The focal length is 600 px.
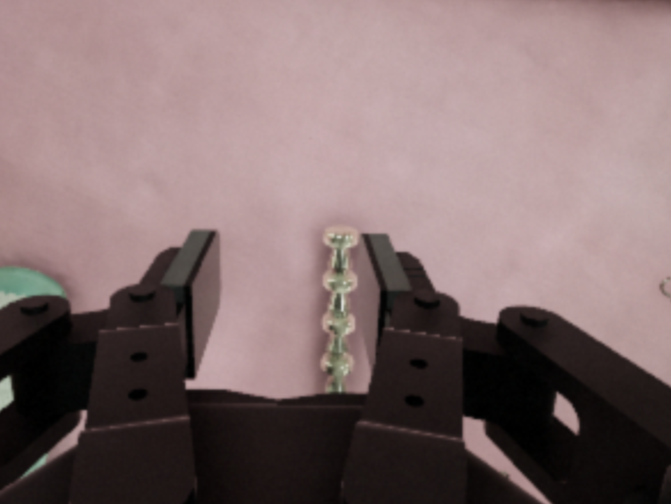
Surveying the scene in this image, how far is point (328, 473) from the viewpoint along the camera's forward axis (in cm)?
7.4

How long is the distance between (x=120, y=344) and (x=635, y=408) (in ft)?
0.241

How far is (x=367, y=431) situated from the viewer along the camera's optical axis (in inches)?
2.69

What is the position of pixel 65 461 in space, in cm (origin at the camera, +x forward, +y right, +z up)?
(7.3, -3.3, -2.6)

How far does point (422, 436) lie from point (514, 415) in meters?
0.050

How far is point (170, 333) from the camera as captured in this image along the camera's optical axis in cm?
9.1

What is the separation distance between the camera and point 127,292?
11.4cm

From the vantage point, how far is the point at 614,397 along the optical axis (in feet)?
0.298

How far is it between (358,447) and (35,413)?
0.232 feet

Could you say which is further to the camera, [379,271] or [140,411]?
[379,271]

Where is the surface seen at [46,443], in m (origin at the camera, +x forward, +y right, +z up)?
(0.106, -0.052, -0.034)

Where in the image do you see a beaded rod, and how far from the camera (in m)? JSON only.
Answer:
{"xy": [337, 353], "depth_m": 0.215}

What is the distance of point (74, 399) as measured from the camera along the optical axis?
10.9cm

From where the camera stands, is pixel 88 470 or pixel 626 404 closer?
pixel 88 470

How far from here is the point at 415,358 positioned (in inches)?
3.46

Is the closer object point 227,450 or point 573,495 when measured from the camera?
point 227,450

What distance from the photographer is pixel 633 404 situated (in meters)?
0.089
